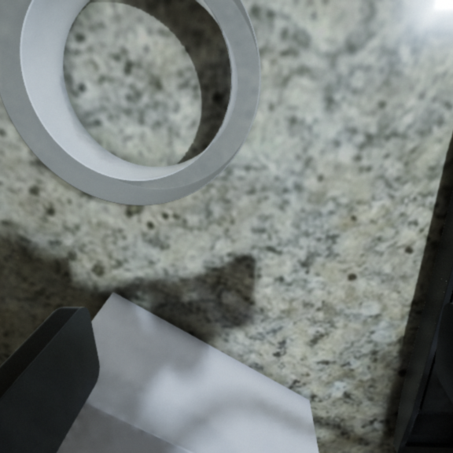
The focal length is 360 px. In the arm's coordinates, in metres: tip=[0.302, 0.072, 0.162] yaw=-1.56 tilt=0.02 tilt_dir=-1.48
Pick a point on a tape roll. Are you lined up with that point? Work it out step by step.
Tape roll: at (48, 130)
Spot straight below the gripper: (262, 215)
Gap right in the image ≈ -0.083 m
Gap up in the image ≈ 0.045 m
Image right, in the arm's axes = (cos(yaw), sin(yaw)) = (cos(-1.56), sin(-1.56)) = (0.011, -1.000)
Image up, in the arm's axes = (-sin(yaw), cos(yaw)) = (1.000, 0.011)
Move = gap right · image right + gap up · image up = -0.083 · (0.011, -1.000) + 0.045 · (1.000, 0.011) = (0.044, 0.083) m
Goal = tip + move = (0.302, 0.072) + (0.044, 0.083) = (0.346, 0.155) m
Length of the move = √(0.044² + 0.083²) = 0.094 m
Lined up (within 0.02 m)? 0.094 ≥ 0.02, so no
